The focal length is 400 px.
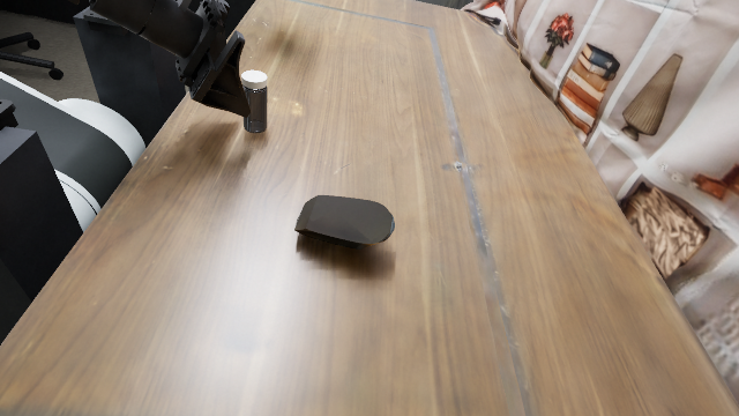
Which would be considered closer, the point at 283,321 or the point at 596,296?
the point at 283,321

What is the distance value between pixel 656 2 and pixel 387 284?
634 millimetres

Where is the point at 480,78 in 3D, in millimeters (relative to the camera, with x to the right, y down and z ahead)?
(257, -300, 931)

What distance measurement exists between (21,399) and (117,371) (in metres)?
0.07

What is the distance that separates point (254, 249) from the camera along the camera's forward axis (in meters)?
0.47

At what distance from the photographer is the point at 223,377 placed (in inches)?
14.40

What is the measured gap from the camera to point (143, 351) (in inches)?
14.52

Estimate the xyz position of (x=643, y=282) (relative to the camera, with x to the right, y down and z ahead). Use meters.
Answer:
(0.374, 0.102, 0.550)

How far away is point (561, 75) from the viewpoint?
34.07 inches

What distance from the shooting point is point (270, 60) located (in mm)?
808

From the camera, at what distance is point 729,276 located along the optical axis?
1.610ft

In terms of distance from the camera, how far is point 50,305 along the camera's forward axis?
383mm

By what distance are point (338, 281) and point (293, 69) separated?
503 mm

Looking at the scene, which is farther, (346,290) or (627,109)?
(627,109)

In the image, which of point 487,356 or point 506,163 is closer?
point 487,356

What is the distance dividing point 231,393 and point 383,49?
0.81 m

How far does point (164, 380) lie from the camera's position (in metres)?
0.35

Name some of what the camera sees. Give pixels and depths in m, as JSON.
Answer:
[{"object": "black computer mouse", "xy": [345, 218], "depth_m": 0.475}]
